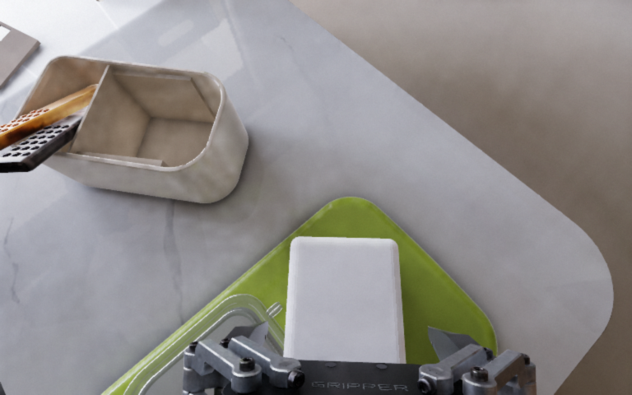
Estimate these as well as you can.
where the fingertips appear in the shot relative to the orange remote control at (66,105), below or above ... Below
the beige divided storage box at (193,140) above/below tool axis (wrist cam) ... 18 centimeters up
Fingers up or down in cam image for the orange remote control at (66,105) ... Up
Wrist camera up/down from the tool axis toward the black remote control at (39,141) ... Up
